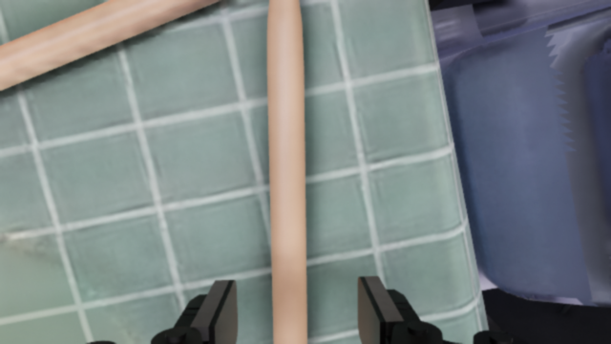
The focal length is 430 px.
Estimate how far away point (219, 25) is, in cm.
18.8
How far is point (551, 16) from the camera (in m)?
0.528
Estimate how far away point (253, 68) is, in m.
0.190
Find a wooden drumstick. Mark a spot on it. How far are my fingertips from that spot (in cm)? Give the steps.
Where the fingertips would meet: at (297, 310), depth ~ 14.7 cm
Wooden drumstick: at (281, 129), depth ~ 17.8 cm
Ahead = object depth - fingertip depth = 17.8 - 14.7 = 3.1 cm
Right of the fingertips ~ -0.7 cm
Down from the fingertips ~ -6.5 cm
Distance = sqrt(ahead**2 + right**2 + down**2) = sqrt(3.1**2 + (-0.7)**2 + (-6.5)**2) = 7.2 cm
